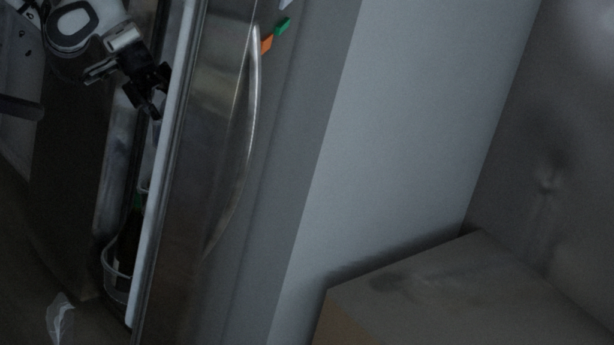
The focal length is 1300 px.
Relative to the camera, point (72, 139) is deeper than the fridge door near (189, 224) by 3.1 ft.
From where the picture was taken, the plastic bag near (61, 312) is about 8.8 ft away.
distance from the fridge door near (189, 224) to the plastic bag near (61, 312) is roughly 1.1 ft
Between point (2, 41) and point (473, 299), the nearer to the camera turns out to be point (473, 299).
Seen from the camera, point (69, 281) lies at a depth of 13.0 ft.
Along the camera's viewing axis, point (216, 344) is 11.1 ft out.
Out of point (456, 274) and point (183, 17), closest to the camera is point (183, 17).
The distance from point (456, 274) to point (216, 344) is 2.2 ft.
